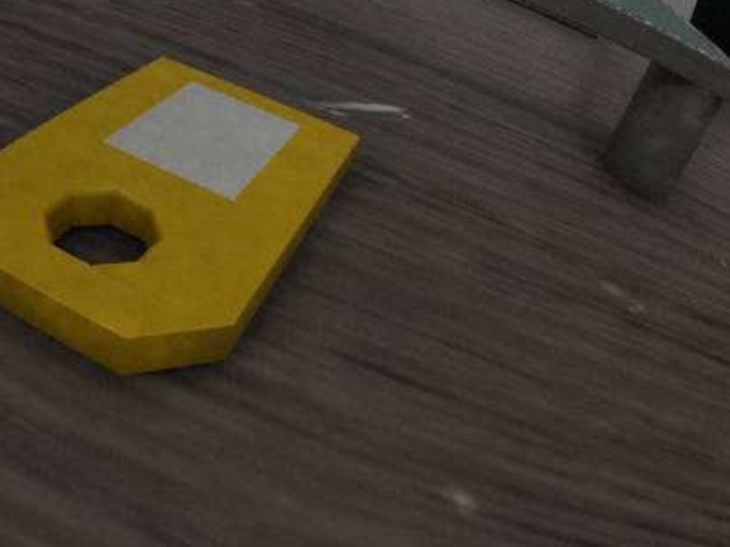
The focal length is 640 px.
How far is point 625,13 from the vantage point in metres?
0.118

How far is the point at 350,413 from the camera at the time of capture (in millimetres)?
67

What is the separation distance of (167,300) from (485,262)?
0.053 m

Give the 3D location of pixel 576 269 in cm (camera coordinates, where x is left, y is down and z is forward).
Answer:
(-3.6, 0.0, 10.6)

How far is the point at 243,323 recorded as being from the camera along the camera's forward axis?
0.067m

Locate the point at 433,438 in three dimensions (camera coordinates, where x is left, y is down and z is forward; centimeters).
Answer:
(-0.7, 1.8, 6.8)

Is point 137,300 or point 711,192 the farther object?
point 711,192

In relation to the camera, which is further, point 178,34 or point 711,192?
point 711,192

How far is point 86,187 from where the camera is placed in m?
0.070

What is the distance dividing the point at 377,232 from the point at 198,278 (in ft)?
0.117

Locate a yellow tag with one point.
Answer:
(230, 205)

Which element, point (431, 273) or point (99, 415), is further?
point (431, 273)

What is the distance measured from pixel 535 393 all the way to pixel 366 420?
2.4 cm

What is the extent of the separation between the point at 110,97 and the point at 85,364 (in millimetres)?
45

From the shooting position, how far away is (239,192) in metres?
0.079

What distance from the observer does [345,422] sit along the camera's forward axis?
0.217 feet

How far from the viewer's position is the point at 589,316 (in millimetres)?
96

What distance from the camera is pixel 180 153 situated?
0.082m
